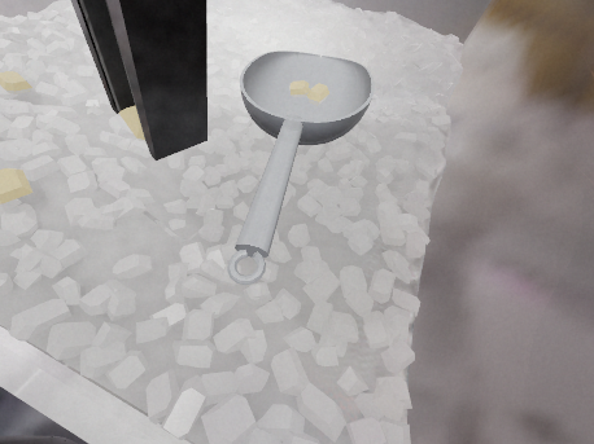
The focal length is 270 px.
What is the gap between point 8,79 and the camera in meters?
0.140

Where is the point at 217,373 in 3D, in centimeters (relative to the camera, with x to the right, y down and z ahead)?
(-2.8, 5.2, 9.6)

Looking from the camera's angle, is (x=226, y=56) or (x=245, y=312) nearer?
(x=245, y=312)

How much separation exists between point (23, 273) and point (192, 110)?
0.084m

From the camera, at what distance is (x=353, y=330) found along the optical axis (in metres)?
0.117

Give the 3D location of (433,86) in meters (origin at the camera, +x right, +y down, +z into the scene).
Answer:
(0.120, -0.120, 0.239)

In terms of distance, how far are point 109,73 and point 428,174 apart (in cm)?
17.0

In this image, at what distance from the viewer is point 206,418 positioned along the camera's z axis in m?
0.083

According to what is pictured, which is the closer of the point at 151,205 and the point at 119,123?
the point at 151,205

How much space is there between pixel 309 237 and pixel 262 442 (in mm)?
86

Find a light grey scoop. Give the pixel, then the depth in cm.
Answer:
[266, 70], 20.2 cm

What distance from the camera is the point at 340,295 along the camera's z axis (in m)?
0.130

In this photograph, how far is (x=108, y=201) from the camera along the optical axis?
5.02 inches

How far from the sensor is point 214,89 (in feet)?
0.673

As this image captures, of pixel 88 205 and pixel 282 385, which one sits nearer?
pixel 282 385

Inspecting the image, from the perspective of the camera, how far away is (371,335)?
4.62 inches

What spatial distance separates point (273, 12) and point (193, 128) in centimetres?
24.9

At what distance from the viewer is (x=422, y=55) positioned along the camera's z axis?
0.255 m
